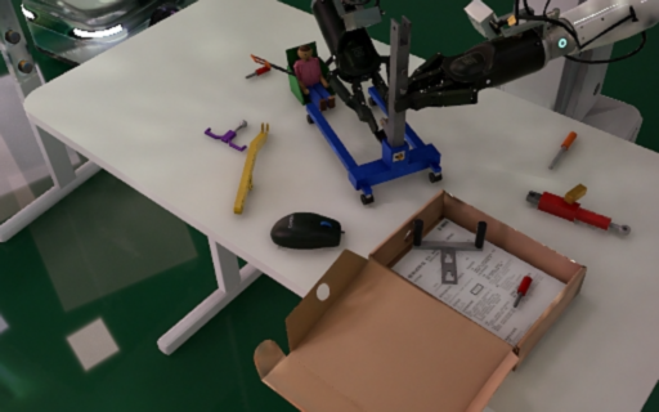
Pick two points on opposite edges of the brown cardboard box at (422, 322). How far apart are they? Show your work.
Real size: about 26.7 cm
Edge pixels: (340, 255), (499, 386)
Size in the image = sqrt((499 - 340)^2 + (386 - 255)^2) = 206 px
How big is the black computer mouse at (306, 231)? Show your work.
Real size: about 11.3 cm
Edge pixels: (270, 231), (344, 231)
Size in the image = 344 - 270 = 74 px
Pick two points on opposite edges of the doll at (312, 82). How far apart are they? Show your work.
Real size: about 12.7 cm
Edge pixels: (298, 48), (324, 110)
Size in the image = sqrt((324 - 298)^2 + (110 - 48)^2) = 67 px
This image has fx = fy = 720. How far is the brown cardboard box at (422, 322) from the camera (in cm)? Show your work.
Depth = focal length * real size / size in the image = 720 * 26.7 / 206 = 93.3 cm
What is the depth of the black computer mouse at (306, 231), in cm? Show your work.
Depth = focal length * real size / size in the image = 720 * 11.3 / 74 = 109.9 cm
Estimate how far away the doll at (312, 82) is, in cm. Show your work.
Depth = focal length * real size / size in the image = 720 * 12.7 / 67 = 136.5 cm
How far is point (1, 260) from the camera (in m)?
2.109
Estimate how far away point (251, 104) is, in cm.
136.0
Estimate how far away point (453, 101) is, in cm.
106.3
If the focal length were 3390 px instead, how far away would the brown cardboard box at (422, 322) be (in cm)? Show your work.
Depth = focal length * real size / size in the image = 3390 * 26.7 / 206 = 439.4 cm
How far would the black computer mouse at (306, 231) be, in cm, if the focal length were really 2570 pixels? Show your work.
Depth = focal length * real size / size in the image = 2570 * 11.3 / 74 = 392.4 cm
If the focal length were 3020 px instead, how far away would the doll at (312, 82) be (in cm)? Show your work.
Depth = focal length * real size / size in the image = 3020 * 12.7 / 67 = 572.4 cm
